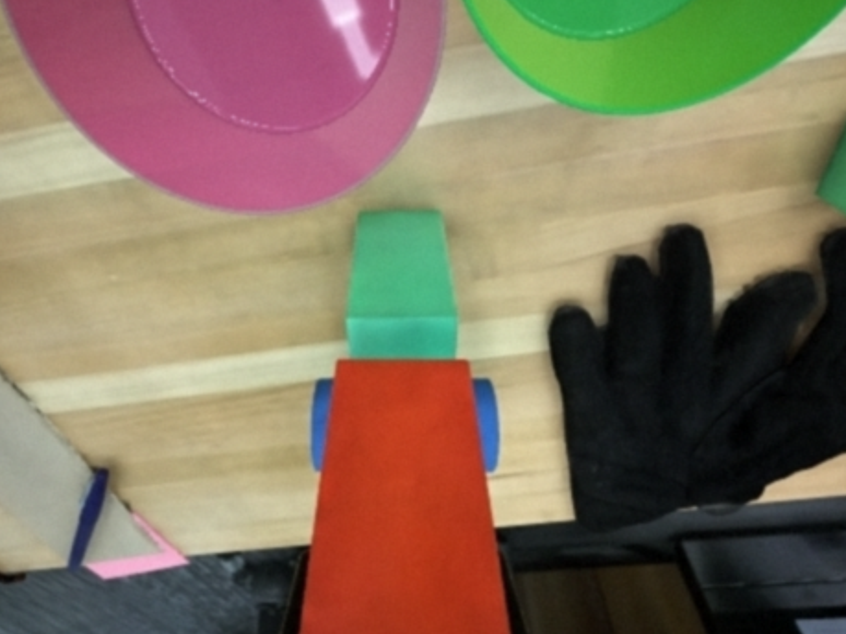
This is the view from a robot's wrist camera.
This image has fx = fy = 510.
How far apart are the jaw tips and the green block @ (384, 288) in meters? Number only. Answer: 0.090
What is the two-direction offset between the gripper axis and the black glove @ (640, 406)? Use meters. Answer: right: 0.132 / down: 0.030
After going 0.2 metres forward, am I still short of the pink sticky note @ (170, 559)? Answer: Yes.
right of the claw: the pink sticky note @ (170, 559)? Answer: No.
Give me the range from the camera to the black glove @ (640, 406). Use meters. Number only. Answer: 0.281
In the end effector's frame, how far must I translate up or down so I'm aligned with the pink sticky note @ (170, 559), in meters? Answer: down: 0.199
